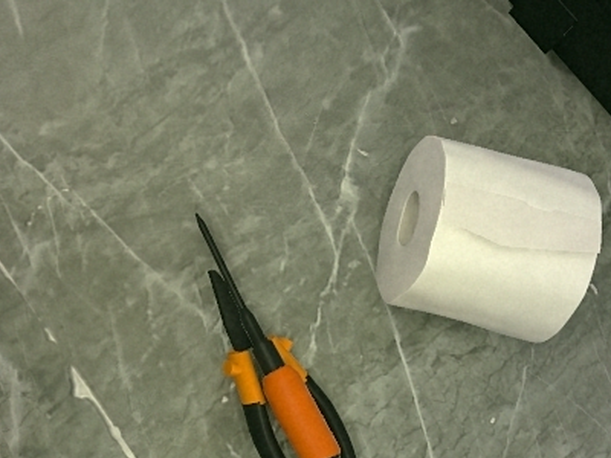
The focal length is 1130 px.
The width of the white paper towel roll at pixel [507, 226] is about 140 mm.
